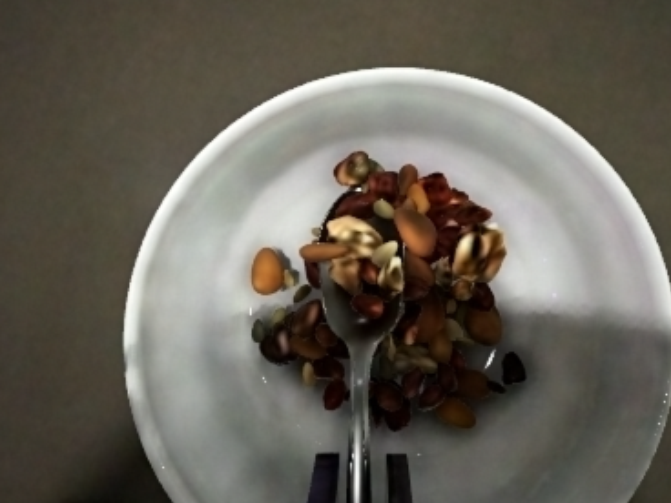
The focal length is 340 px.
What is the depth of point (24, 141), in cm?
18.1
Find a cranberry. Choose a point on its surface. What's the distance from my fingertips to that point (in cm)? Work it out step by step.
Where the fingertips would meet: at (360, 479), depth ≈ 10.8 cm
Cranberry: at (334, 390), depth ≈ 13.7 cm
Ahead = object depth - fingertip depth = 13.7 - 10.8 = 2.9 cm
Right of the fingertips ≈ -1.1 cm
Down from the fingertips ≈ -1.4 cm
Straight-line distance = √(ahead² + right² + down²) = √(2.9² + (-1.1)² + (-1.4)²) = 3.4 cm
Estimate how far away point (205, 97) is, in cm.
18.2
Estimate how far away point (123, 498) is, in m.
0.166
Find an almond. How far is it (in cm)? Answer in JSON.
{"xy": [471, 385], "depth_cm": 14.3}
